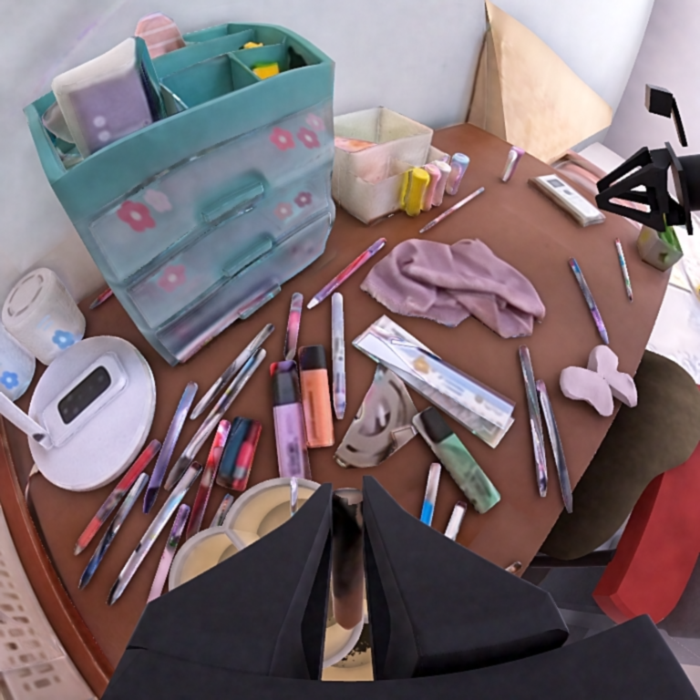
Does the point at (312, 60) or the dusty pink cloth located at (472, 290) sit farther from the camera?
dusty pink cloth located at (472, 290)
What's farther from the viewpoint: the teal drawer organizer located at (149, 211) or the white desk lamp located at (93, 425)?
white desk lamp
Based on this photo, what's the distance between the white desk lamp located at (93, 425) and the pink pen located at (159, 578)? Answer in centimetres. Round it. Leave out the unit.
15
